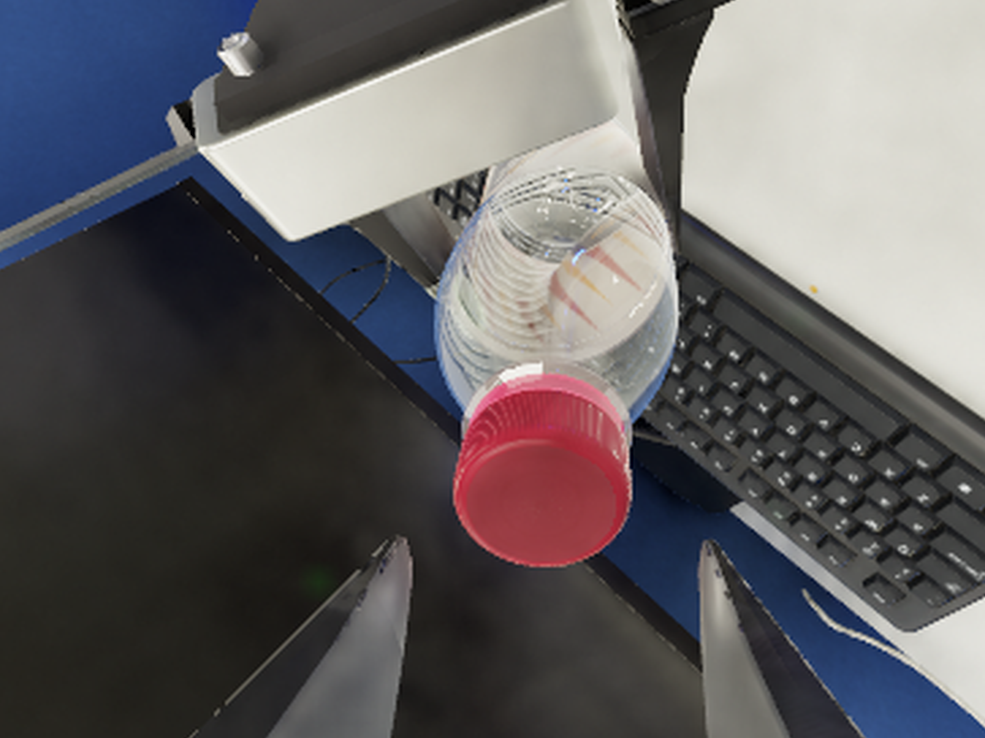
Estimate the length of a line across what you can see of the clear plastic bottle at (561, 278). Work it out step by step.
True span ≈ 5.7 cm
Edge pixels: (445, 269), (677, 288)
Span in pixels = sqrt((677 - 445)^2 + (288 - 269)^2) = 233 px
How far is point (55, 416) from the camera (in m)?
0.38
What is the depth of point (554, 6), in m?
0.10
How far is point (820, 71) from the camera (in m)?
0.27
